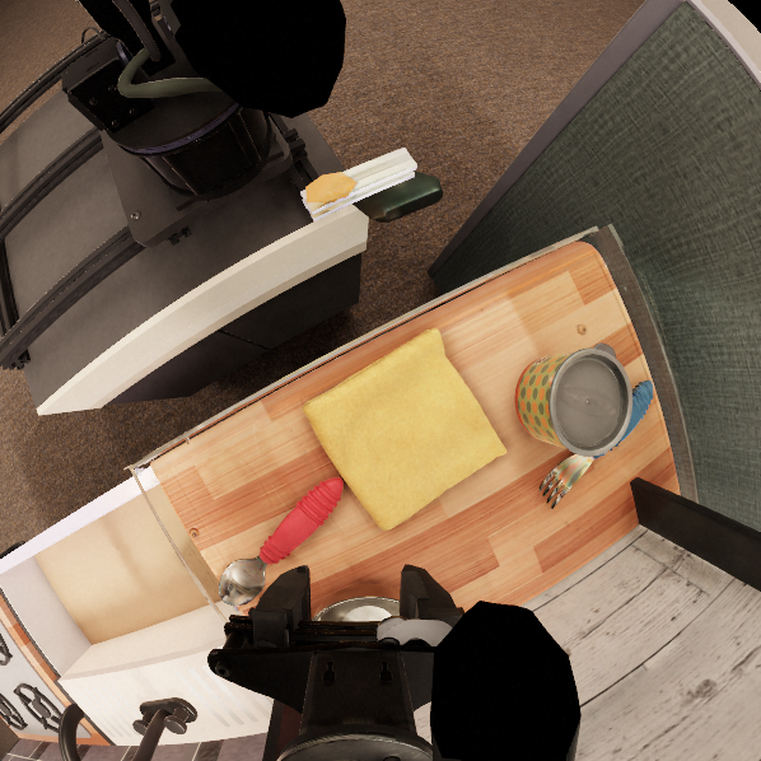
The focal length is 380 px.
Operator: Before grasping the fork at pixel (563,474), should you move the gripper right? True or false?
Robot: true
Operator: What is the lateral distance, with direction, from the gripper tips to the point at (117,611)? Round it.
Robot: 0.30 m left
Operator: how much do i slide the jaws over and up or down so they're lined up on the yellow napkin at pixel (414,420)
Round it.
Robot: 0.04 m right, then 0.08 m up
Operator: How much does the wrist need to advance for the fingertips to be even with the yellow napkin? Round it.
Robot: 0.08 m
